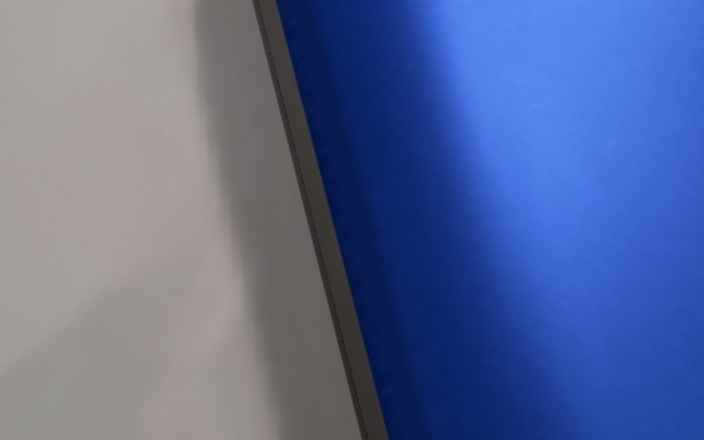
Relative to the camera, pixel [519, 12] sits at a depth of 15.0 cm.
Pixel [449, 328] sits 13.4 cm from the camera.
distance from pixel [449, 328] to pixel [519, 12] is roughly 4.1 cm
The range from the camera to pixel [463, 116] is 14.3 cm.
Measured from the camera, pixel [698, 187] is 14.5 cm away.
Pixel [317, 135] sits 14.7 cm from the camera.
